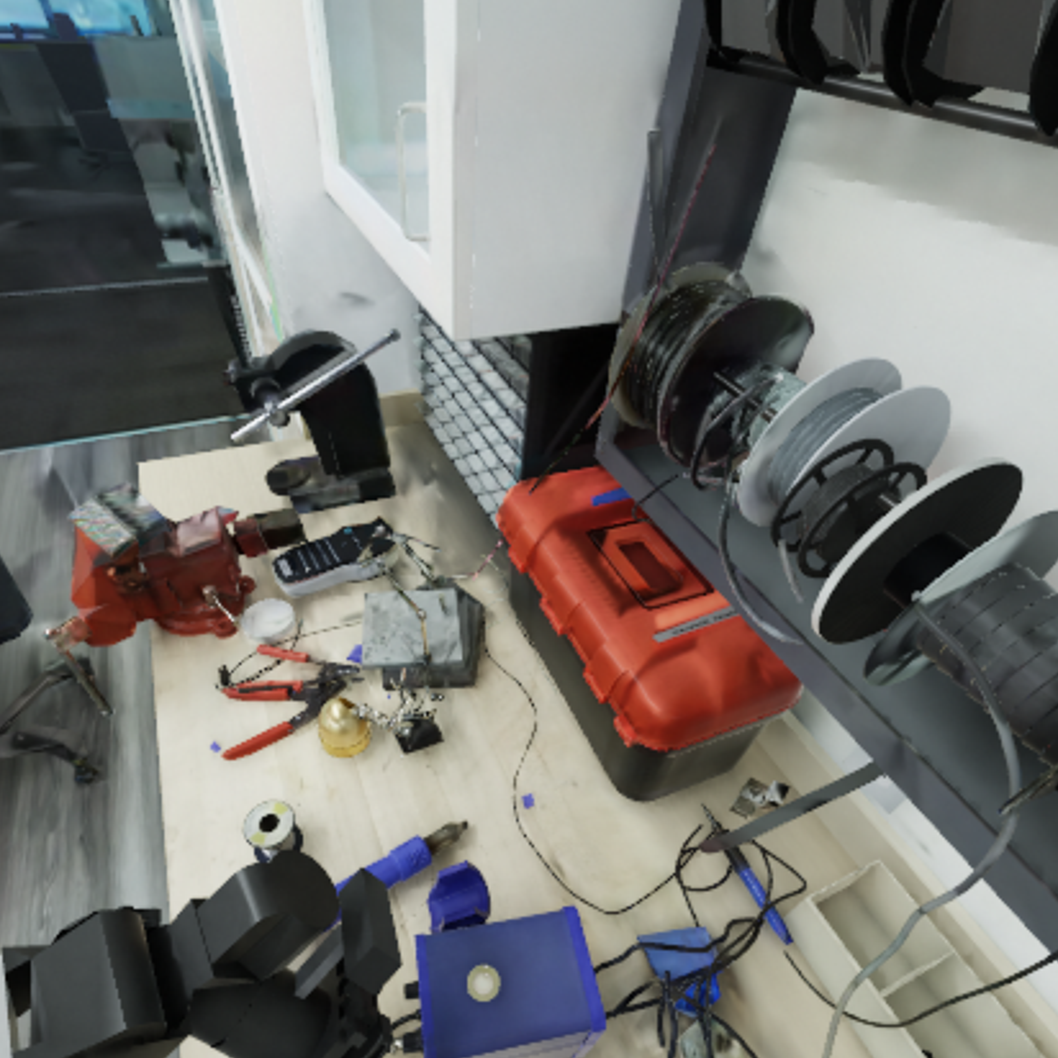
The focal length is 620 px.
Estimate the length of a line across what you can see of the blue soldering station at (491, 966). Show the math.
True span ≈ 17.9 cm
Edge pixels: (403, 987), (587, 944)
Apparent span = √((587 - 403)² + (987 - 944)²) = 189 px
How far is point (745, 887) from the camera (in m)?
0.730
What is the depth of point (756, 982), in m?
0.661
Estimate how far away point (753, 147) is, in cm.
62.2
